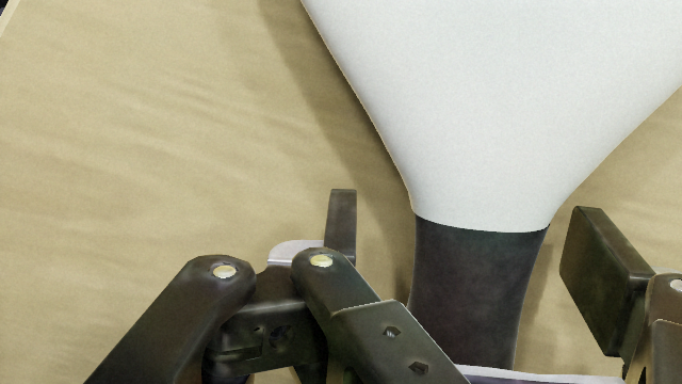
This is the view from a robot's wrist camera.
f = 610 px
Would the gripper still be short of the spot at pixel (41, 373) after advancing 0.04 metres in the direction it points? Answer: No.
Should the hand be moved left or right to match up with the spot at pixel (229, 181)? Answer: Pretty sure it's left.
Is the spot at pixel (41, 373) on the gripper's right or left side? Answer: Going by the photo, left.
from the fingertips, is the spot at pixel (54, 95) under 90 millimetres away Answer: No.
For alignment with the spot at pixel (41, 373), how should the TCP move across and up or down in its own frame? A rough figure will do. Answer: The gripper should go 0.14 metres left and 0.07 metres down.
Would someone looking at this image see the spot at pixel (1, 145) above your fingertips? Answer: Yes.
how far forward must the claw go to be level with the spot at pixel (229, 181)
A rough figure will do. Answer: 0.02 metres from the fingertips.
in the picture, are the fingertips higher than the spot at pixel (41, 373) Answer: Yes.
